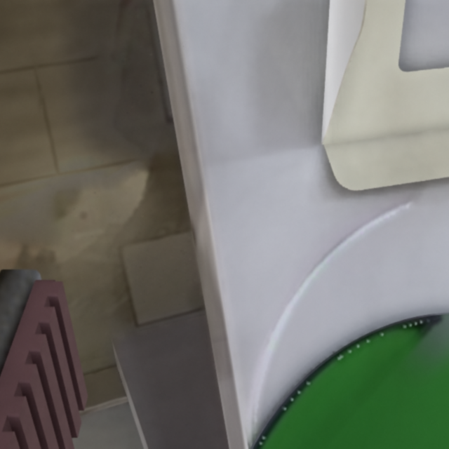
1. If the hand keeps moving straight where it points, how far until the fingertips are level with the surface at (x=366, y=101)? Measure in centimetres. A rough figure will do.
16 centimetres forward.
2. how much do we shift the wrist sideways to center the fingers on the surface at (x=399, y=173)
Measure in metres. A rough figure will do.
From here, 0.04 metres right.
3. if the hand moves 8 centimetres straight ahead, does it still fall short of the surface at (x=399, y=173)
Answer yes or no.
Yes
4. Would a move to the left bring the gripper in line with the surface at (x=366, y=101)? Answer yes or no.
No
